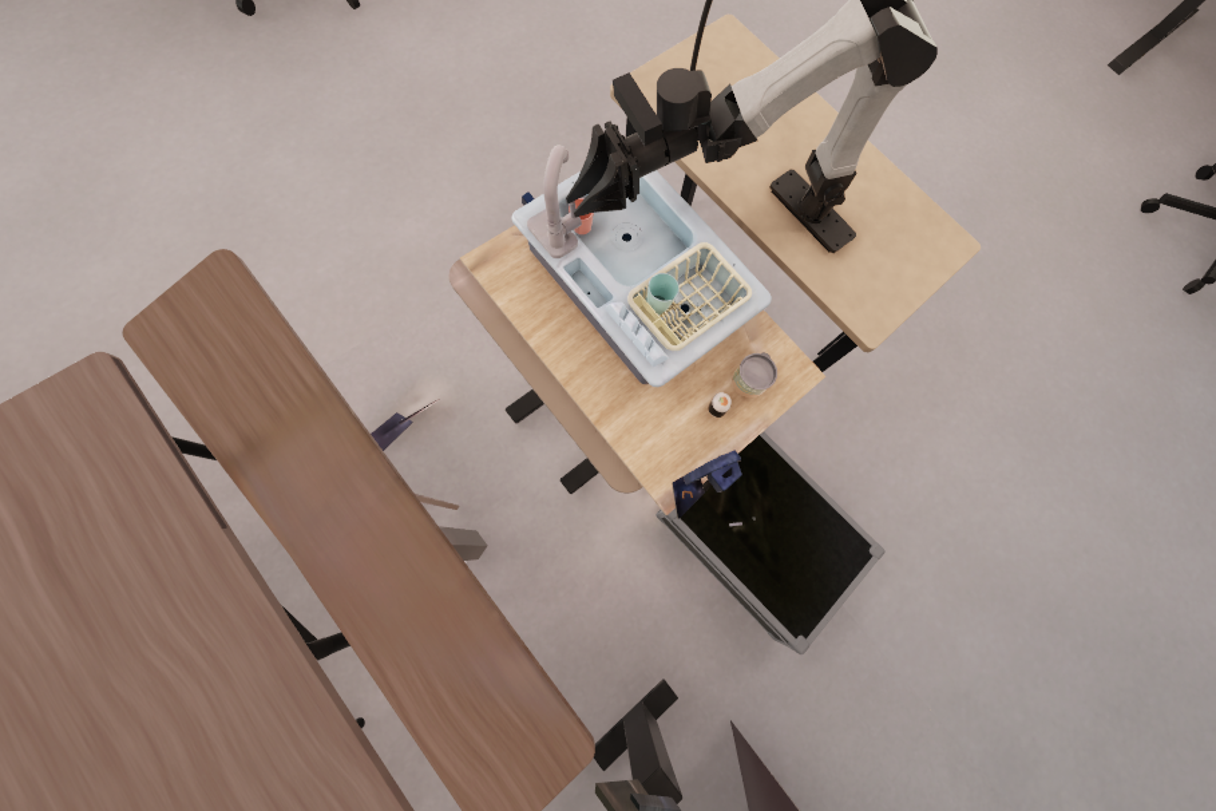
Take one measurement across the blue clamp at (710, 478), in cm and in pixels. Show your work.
Physical span ≈ 13.0 cm
Opposite edges: (674, 501), (740, 460)
Span in the image = √((740 - 674)² + (501 - 460)²) = 78 px
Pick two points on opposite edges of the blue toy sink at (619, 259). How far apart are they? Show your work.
Physical span ≈ 27.2 cm
Opposite edges: (572, 300), (688, 203)
Span in the image = √((688 - 572)² + (300 - 203)²) = 151 px
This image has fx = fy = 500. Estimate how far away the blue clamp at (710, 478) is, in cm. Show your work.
Distance from the camera = focal length · physical span / span in the image = 500 · 13.0 / 78 = 83.3 cm
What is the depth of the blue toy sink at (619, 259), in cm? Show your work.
Distance from the camera = focal length · physical span / span in the image = 500 · 27.2 / 151 = 90.1 cm
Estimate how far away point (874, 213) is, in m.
1.070
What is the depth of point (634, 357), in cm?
80.6
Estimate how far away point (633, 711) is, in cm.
132.2
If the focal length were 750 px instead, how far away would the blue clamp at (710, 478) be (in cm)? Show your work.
Distance from the camera = focal length · physical span / span in the image = 750 · 13.0 / 78 = 125.0 cm
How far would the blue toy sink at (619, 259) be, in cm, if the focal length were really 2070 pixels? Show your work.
Distance from the camera = focal length · physical span / span in the image = 2070 · 27.2 / 151 = 372.9 cm
